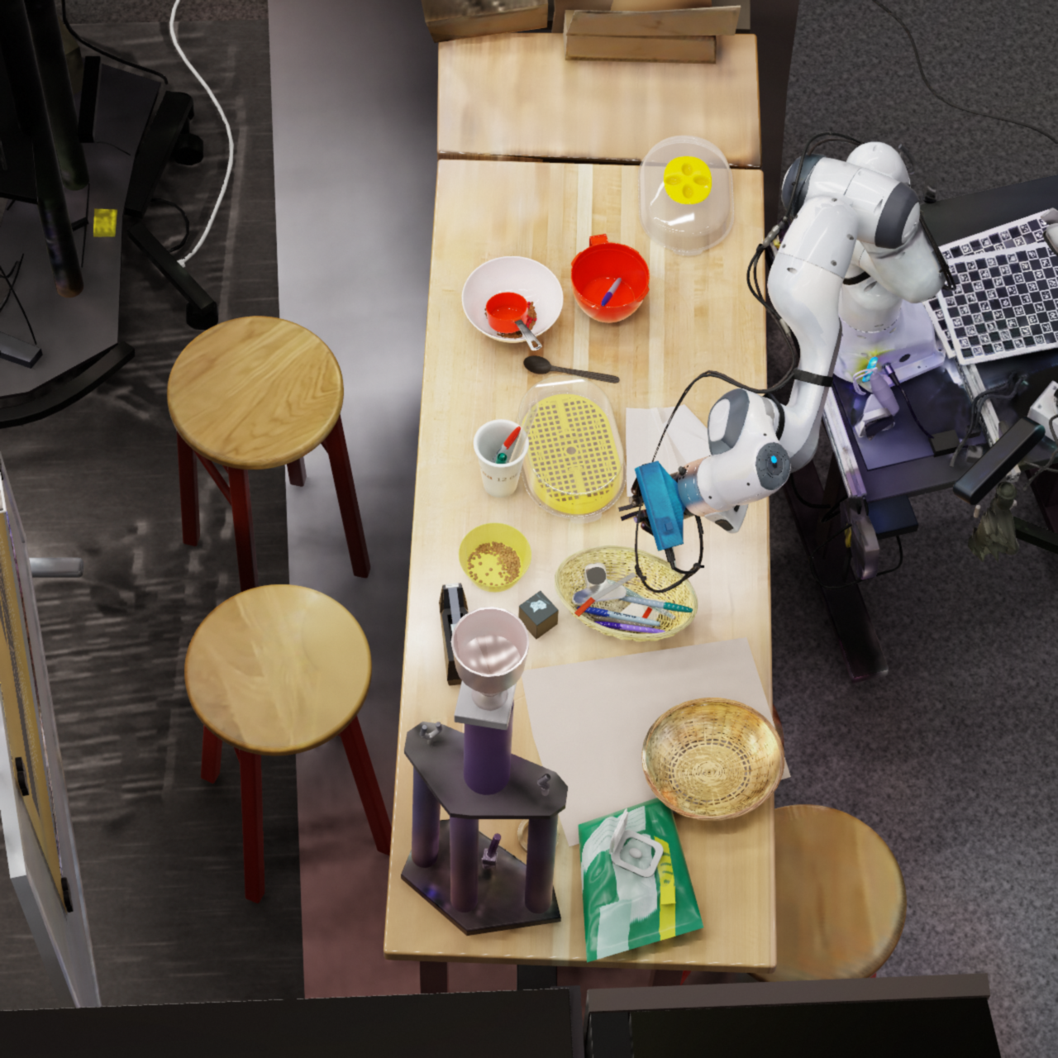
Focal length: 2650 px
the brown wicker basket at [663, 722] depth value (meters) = 4.21
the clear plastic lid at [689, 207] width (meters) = 0.17
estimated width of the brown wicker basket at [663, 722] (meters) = 0.23
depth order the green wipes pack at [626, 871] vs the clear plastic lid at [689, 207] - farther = clear plastic lid
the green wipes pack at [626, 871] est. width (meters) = 0.17
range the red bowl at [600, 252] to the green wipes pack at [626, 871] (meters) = 1.16
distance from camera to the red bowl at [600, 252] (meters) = 4.64
